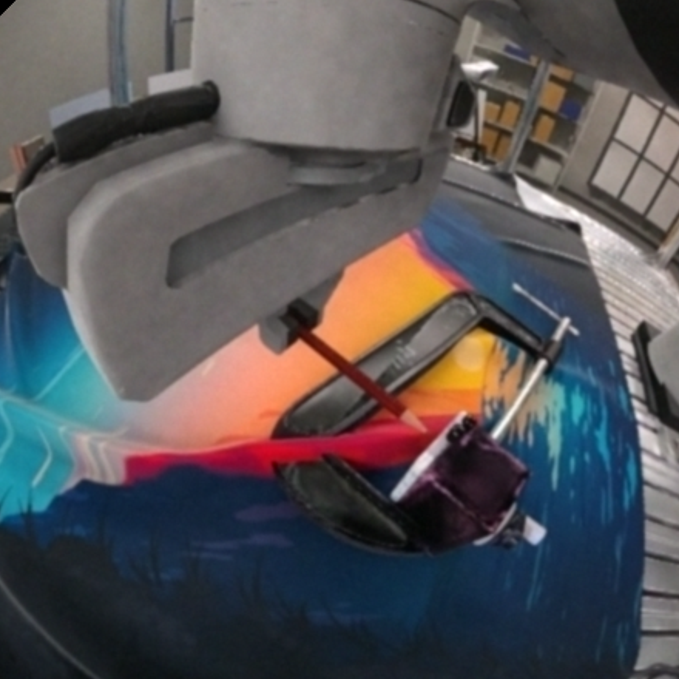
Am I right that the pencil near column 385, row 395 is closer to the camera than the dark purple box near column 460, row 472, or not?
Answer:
no
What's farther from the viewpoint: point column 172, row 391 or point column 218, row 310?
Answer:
point column 172, row 391
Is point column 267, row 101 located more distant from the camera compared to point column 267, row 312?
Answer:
no
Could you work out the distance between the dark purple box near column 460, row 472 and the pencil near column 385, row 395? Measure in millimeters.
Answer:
54 millimeters
